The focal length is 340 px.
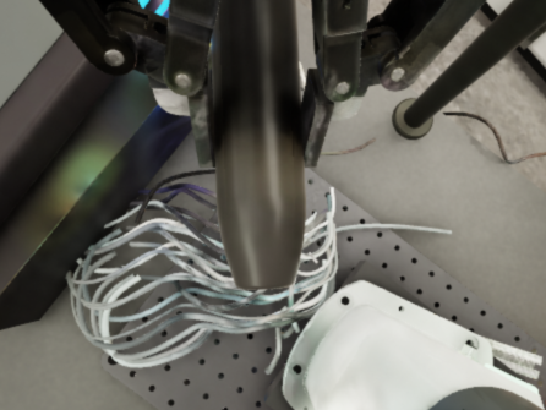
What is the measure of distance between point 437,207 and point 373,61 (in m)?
0.337

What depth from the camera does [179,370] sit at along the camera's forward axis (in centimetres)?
35.8

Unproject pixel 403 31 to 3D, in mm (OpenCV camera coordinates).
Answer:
(46, -61, 120)

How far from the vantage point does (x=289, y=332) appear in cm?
35.4

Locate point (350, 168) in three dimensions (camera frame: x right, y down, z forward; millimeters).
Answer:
(97, -44, 411)

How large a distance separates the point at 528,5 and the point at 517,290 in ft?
1.049

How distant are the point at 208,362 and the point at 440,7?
1.197 feet

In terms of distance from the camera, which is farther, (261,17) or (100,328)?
(100,328)

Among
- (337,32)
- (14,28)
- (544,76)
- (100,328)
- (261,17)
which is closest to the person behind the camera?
(337,32)

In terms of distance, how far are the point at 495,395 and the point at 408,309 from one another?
117 mm

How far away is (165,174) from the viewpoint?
41.0cm

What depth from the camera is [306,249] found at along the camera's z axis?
0.379 metres

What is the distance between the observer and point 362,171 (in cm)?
41.0

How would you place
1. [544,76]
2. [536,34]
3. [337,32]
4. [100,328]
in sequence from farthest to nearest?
[544,76]
[536,34]
[100,328]
[337,32]

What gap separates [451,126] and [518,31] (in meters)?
0.197

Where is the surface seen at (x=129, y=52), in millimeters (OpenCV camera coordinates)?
(-40, -43, 103)

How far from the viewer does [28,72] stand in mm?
284

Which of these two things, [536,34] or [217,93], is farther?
[536,34]

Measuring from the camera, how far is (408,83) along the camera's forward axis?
118 millimetres

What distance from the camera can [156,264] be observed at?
15.44 inches

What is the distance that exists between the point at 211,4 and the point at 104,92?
0.277 meters

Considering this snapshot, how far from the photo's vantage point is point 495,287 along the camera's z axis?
0.386 m

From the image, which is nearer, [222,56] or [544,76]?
[222,56]
